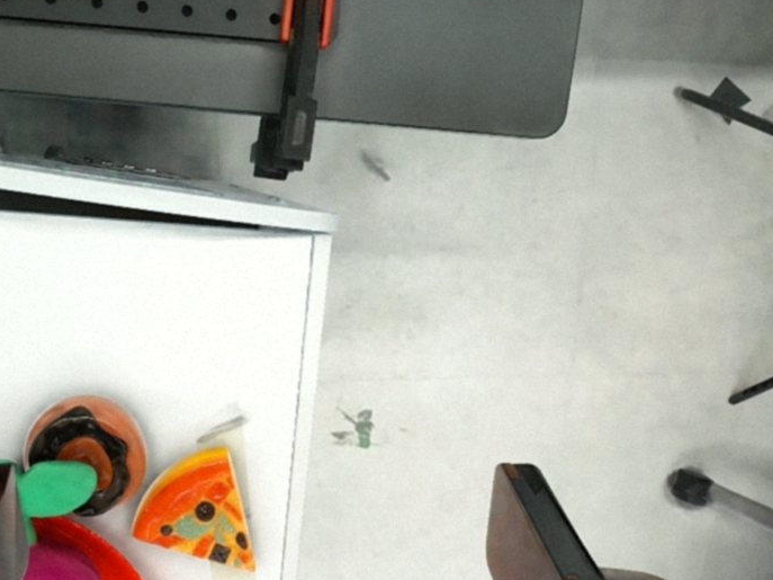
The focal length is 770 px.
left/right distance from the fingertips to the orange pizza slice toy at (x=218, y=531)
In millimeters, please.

left by 25 mm

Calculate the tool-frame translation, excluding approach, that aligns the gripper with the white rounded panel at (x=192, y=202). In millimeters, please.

left by 31 mm, up by 11 mm

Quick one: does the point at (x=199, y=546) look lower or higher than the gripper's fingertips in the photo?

lower

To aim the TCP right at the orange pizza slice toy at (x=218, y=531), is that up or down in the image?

down

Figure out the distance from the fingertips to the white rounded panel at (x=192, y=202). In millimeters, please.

198 mm

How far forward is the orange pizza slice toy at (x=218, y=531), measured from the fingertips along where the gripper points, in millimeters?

197 mm

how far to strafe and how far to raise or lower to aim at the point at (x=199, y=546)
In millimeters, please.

left by 35 mm, down by 167 mm

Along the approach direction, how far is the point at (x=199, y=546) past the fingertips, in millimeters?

196 mm

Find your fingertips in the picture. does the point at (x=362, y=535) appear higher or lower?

lower

